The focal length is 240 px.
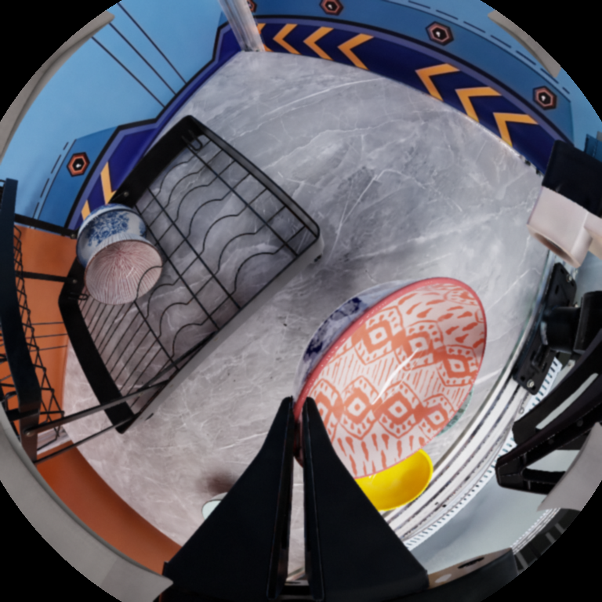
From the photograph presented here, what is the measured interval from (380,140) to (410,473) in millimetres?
452

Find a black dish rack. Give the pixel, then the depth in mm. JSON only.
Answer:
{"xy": [160, 158], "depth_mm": 281}

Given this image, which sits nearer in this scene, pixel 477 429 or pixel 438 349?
pixel 438 349

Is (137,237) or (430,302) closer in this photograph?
(430,302)

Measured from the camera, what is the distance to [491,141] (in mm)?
247

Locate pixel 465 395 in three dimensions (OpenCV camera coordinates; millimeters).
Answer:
(102, 59, 118)

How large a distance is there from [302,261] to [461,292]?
0.160 meters

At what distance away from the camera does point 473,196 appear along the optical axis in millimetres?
255

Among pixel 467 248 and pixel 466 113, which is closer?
pixel 467 248

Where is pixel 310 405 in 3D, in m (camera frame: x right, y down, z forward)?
(0.003, 0.039, 0.084)

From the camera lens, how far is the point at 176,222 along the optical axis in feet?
1.047

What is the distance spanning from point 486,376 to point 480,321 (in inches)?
9.25

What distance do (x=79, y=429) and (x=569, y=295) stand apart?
1.065 m

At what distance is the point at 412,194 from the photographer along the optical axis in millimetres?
269

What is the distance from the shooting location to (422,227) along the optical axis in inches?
10.53

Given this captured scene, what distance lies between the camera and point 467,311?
0.339ft

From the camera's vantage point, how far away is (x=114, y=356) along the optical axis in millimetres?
338

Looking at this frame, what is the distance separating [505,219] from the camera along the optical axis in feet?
0.809
